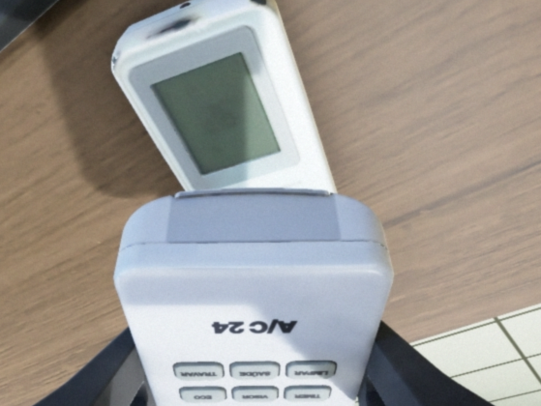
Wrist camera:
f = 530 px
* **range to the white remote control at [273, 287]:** 0.083 m
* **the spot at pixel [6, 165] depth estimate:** 0.183 m
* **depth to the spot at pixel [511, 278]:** 0.240 m
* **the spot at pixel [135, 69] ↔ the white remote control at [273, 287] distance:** 0.077 m
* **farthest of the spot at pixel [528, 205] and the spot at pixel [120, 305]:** the spot at pixel [120, 305]
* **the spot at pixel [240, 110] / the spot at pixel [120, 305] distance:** 0.143 m
